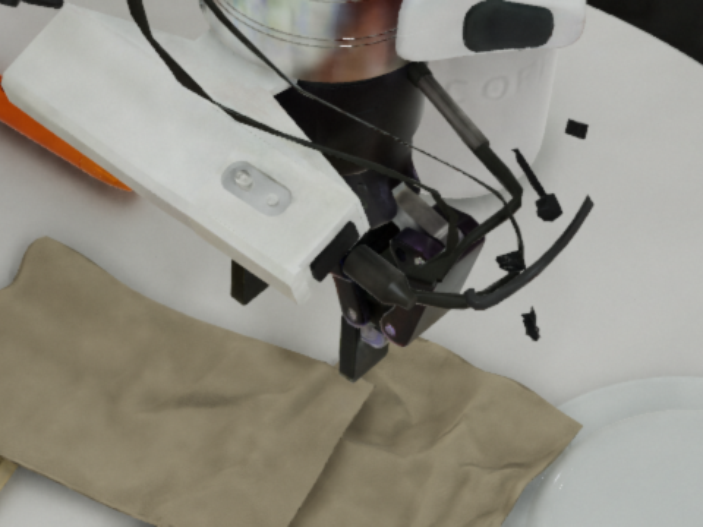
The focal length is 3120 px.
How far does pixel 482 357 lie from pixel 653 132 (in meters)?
0.159

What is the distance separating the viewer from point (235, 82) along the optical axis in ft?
3.431

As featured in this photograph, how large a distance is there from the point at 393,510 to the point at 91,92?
0.990ft

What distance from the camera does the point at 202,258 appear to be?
1374 mm

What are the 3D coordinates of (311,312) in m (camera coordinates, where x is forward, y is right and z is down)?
(1.355, -0.017, 0.021)

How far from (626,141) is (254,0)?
43.0cm

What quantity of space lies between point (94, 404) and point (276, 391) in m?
0.077

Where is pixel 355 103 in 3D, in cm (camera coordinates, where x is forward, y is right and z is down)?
(106.6, 0.1, -5.5)

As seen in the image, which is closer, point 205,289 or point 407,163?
point 407,163

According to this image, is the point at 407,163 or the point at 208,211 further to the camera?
the point at 407,163

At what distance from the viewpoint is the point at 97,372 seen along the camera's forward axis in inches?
52.17

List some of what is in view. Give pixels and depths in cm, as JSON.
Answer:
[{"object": "brown napkin", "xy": [194, 425], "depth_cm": 130.5}]

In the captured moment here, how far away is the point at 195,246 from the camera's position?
1378 mm

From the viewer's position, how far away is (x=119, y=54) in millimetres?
1048

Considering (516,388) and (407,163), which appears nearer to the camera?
(407,163)

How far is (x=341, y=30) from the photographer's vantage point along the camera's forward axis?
3.376 ft

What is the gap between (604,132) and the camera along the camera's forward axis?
143.2 cm

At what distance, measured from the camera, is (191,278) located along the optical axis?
1.366m
